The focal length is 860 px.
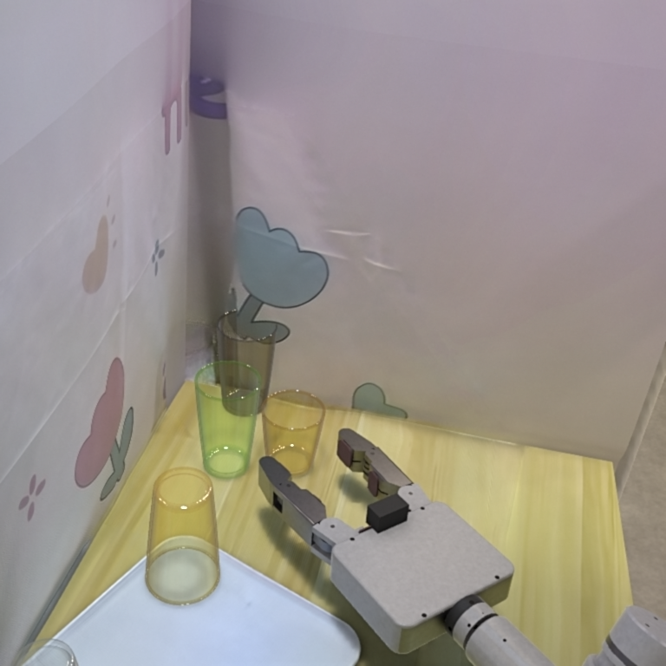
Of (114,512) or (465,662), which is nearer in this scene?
(465,662)

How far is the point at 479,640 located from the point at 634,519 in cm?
151.6

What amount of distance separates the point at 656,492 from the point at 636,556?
25.9 centimetres

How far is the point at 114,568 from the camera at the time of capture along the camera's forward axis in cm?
97.0

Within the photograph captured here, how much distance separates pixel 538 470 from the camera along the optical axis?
1.17m

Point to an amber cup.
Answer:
(301, 417)

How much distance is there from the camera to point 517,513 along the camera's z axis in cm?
109.7

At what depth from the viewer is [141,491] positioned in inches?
42.30

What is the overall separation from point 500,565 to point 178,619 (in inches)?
13.62

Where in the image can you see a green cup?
[234, 407]

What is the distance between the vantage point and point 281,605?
94.0cm

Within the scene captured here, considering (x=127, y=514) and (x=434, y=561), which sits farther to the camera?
(x=127, y=514)

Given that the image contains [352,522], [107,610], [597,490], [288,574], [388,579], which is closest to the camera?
[388,579]

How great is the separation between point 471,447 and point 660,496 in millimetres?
1269

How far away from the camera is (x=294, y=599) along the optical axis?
94.5cm

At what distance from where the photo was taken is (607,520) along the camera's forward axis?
3.608ft

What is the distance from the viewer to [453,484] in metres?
1.13

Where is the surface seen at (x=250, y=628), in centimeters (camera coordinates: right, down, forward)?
(-8.8, 31.5, 91.2)

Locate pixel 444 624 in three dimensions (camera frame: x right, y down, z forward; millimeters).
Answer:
(109, 285, 836)
